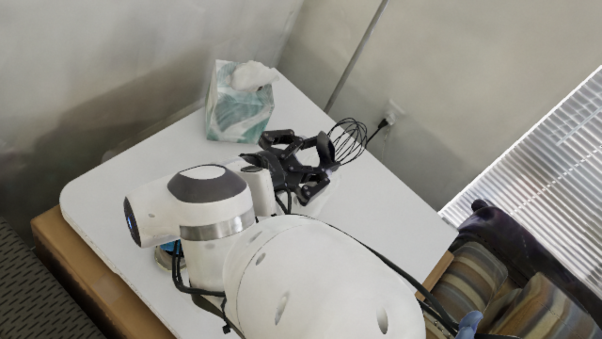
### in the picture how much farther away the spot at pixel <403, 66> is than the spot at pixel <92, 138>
It's 22.7 cm deeper.

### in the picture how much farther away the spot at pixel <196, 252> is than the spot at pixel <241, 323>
It's 22.4 cm deeper.

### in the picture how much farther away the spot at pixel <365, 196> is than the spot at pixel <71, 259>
It's 24.0 cm deeper.

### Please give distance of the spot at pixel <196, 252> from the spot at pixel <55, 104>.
About 64.6 cm.

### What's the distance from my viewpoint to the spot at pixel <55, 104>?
Roughly 104.0 cm from the viewpoint.

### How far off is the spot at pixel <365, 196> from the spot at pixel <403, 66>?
About 53.9 cm.

